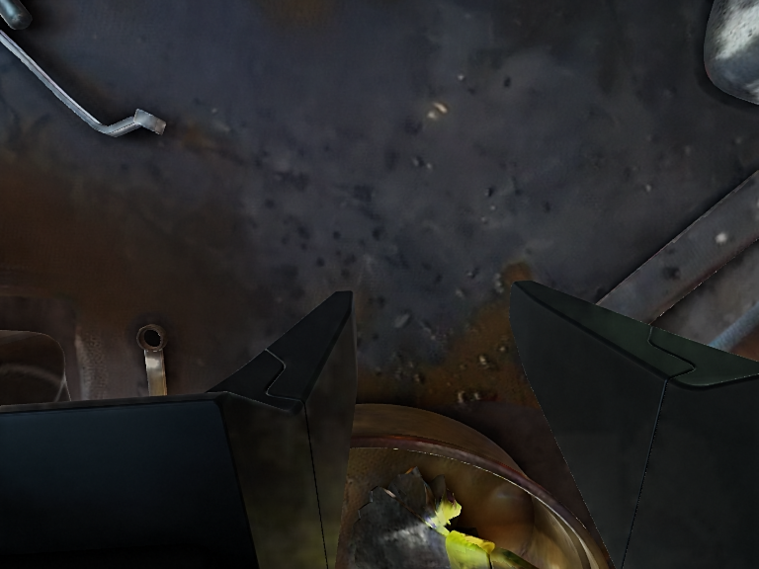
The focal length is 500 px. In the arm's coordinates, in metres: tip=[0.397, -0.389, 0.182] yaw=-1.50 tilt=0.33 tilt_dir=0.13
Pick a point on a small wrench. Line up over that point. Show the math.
Small wrench: at (155, 373)
Going straight down, the gripper lands at: (404, 265)
Offset right in the picture ~ -0.124 m
Offset up in the picture ~ -0.045 m
Picture right, in the arm's axes = (cos(yaw), sin(yaw)) = (cos(-1.50), sin(-1.50)) = (0.071, -0.997)
Picture up, in the arm's axes = (-sin(yaw), cos(yaw)) = (0.997, 0.071)
Move = offset right * picture right + offset up * picture up = -0.124 * (0.071, -0.997) + (-0.045) * (0.997, 0.071) = (-0.054, 0.120) m
New position = tip + move = (0.397, -0.389) + (-0.054, 0.120) = (0.343, -0.269) m
Distance to move = sqrt((-0.054)**2 + 0.120**2) = 0.132 m
Lined up before the move (within 0.02 m)? 0.132 >= 0.02, so no
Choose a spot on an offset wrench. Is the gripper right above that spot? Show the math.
Offset wrench: at (143, 120)
Going straight down, the gripper lands at: (404, 265)
Offset right in the picture ~ -0.111 m
Offset up in the picture ~ 0.071 m
Picture right, in the arm's axes = (cos(yaw), sin(yaw)) = (cos(-1.50), sin(-1.50)) = (0.071, -0.997)
Picture up, in the arm's axes = (-sin(yaw), cos(yaw)) = (0.997, 0.071)
Move = offset right * picture right + offset up * picture up = -0.111 * (0.071, -0.997) + 0.071 * (0.997, 0.071) = (0.063, 0.116) m
New position = tip + move = (0.397, -0.389) + (0.063, 0.116) = (0.460, -0.273) m
Distance to move = sqrt(0.063**2 + 0.116**2) = 0.132 m
Lined up (within 0.02 m)? 0.132 >= 0.02, so no
